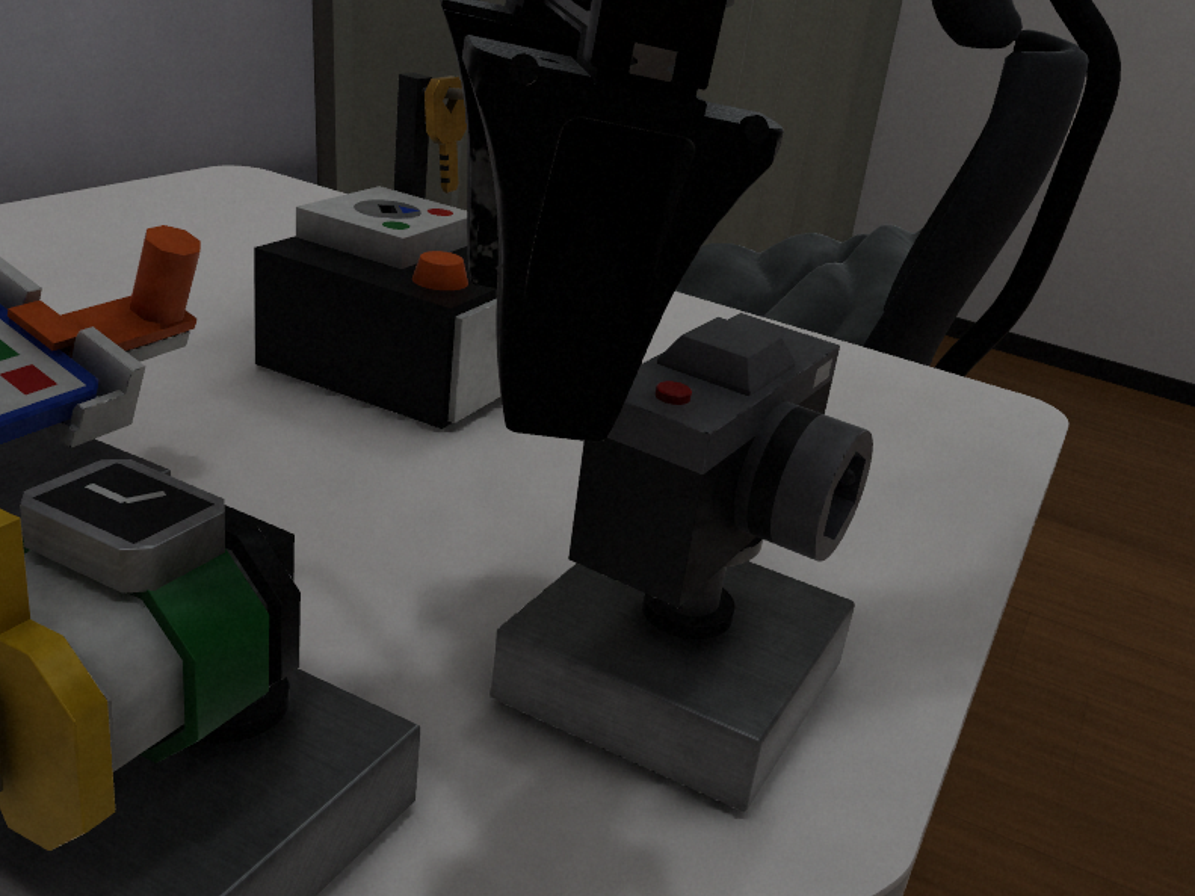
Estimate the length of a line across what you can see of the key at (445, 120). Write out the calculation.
Real span: about 5.4 cm
Endpoints: (442, 77), (450, 191)
Span in pixels = sqrt((450 - 442)^2 + (191 - 77)^2) = 114 px
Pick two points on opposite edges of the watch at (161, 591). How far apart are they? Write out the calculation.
Real span: about 6.0 cm
Endpoints: (89, 464), (232, 716)
Span in pixels = sqrt((232 - 89)^2 + (716 - 464)^2) = 290 px
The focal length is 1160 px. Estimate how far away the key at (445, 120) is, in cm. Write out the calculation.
Distance from the camera = focal length * real span / span in pixels = 1160 * 5.4 / 114 = 54.9 cm
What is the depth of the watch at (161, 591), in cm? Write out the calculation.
Distance from the camera = focal length * real span / span in pixels = 1160 * 6.0 / 290 = 24.0 cm
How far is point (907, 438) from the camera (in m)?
0.571
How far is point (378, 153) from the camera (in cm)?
121.6
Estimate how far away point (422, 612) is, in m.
0.378
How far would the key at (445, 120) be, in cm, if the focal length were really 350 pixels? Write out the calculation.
Distance from the camera = focal length * real span / span in pixels = 350 * 5.4 / 114 = 16.6 cm
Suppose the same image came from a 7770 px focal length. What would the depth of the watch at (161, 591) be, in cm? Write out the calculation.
Distance from the camera = focal length * real span / span in pixels = 7770 * 6.0 / 290 = 160.8 cm
